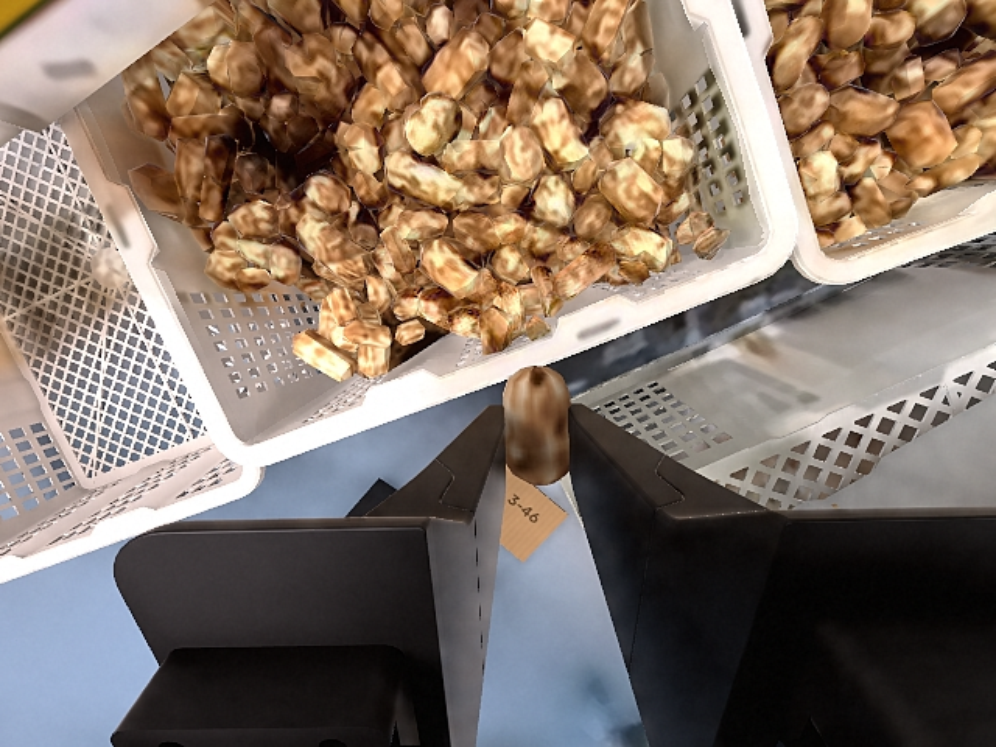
how far do I still have to push forward to be even with the white basket seen at 862,360
Answer in inches. A rough figure will do. Return JSON. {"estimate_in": 6}
How far should you strafe to line up with the white basket seen at 862,360 (inches)? A rough figure will do. Return JSON. Count left as positive. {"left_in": -9}
